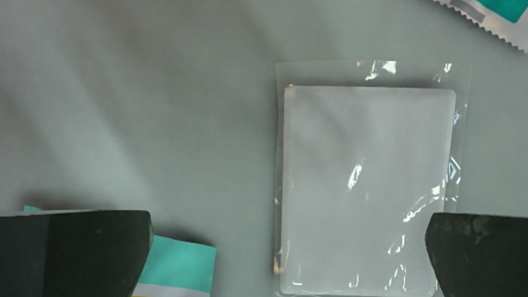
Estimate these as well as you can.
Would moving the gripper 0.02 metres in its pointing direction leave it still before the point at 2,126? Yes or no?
Yes.

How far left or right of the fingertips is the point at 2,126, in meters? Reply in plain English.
From here, 0.12 metres to the left.

